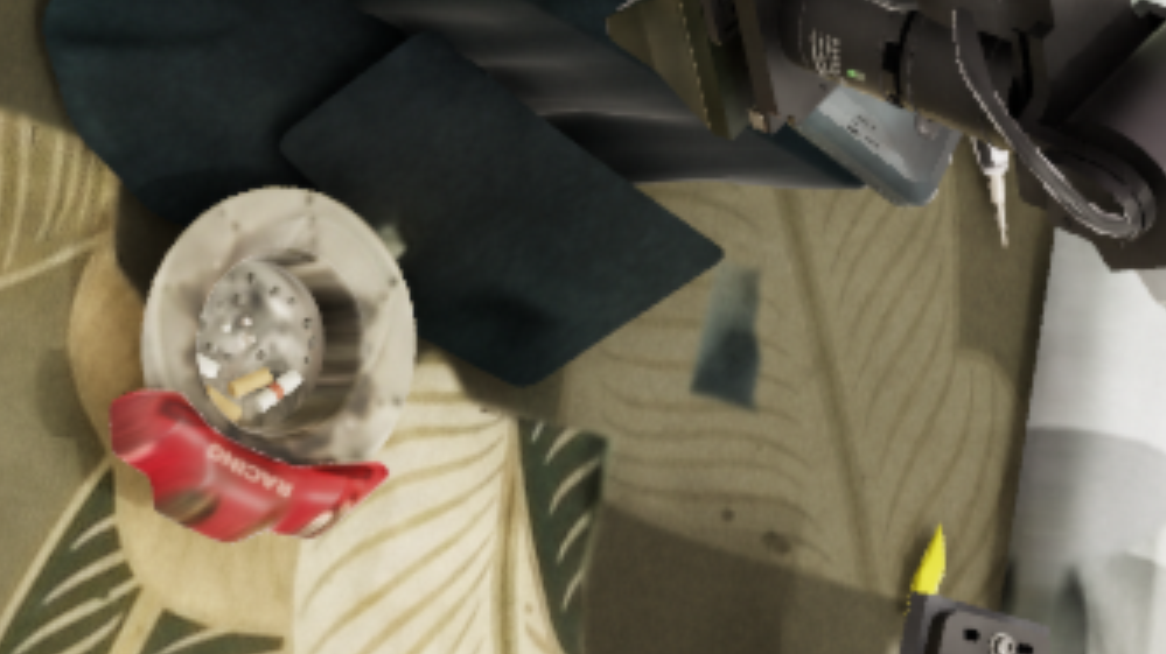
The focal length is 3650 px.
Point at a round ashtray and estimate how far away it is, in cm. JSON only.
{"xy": [351, 288], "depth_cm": 167.3}
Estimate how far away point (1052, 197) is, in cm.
126.6
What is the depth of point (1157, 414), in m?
1.932
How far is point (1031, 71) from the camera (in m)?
1.286
